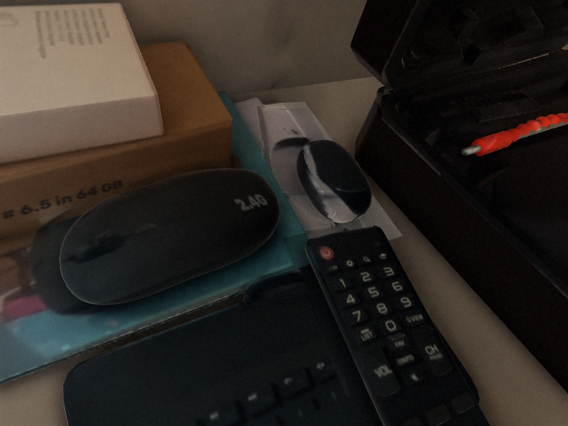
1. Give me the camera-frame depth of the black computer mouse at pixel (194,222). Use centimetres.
The z-distance from the camera to the black computer mouse at pixel (194,222) is 14.6 cm.
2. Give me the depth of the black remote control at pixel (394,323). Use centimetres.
The z-distance from the camera to the black remote control at pixel (394,323) is 15.6 cm.
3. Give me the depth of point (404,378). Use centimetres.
The z-distance from the camera to point (404,378) is 14.3 cm.
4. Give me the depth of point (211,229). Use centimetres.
The z-distance from the camera to point (211,229) is 14.7 cm.
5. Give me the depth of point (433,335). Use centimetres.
The z-distance from the camera to point (433,335) is 15.6 cm.
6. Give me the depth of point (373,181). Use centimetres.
The z-distance from the camera to point (373,181) is 24.1 cm.
